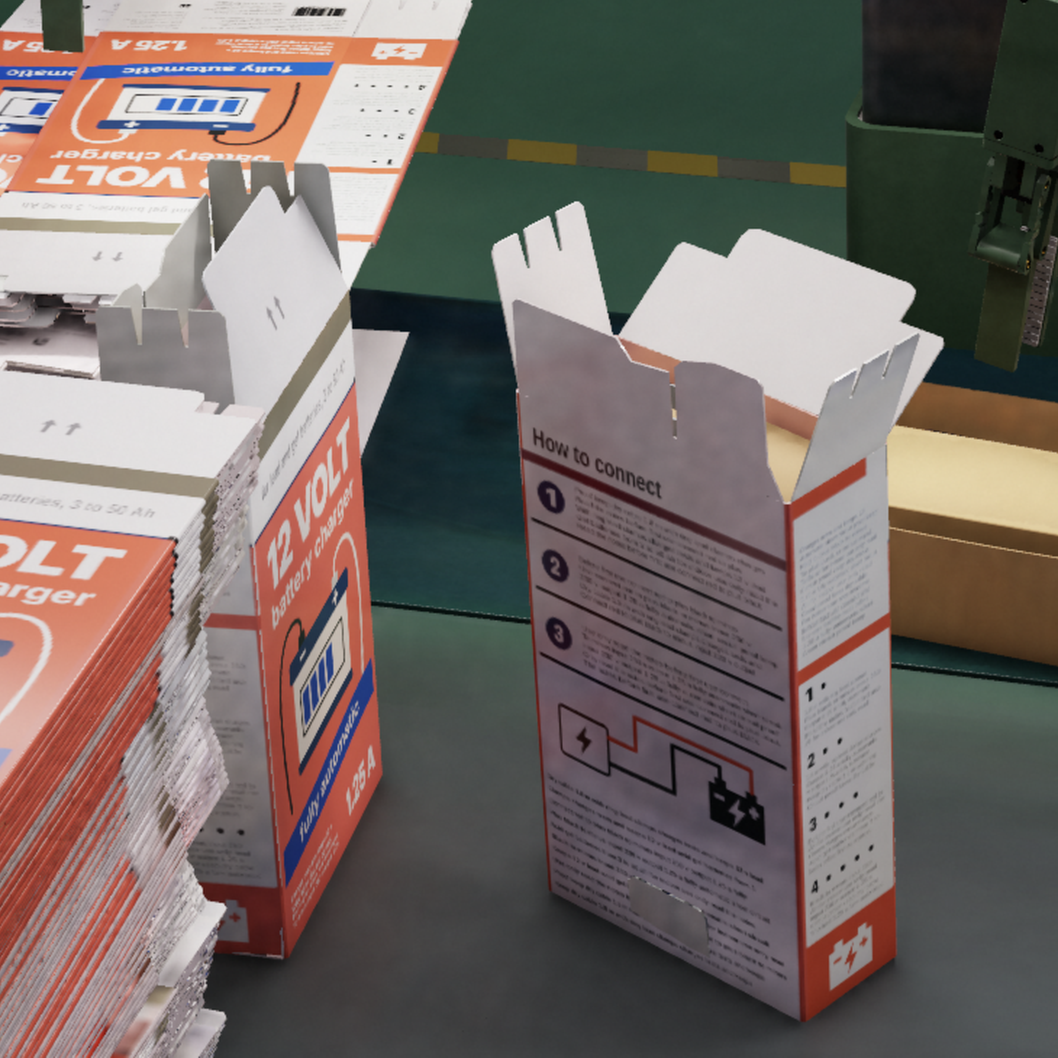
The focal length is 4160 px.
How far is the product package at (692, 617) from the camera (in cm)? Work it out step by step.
Real span ≈ 33.1 cm
Endpoints: (667, 952), (720, 255)
Span in the image = √((720 − 667)² + (952 − 255)²) = 699 px
Distance = focal length × real span / span in the image = 4160 × 33.1 / 699 = 197.0 cm
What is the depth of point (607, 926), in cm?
198.4
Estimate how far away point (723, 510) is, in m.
1.81
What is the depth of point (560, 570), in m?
1.91
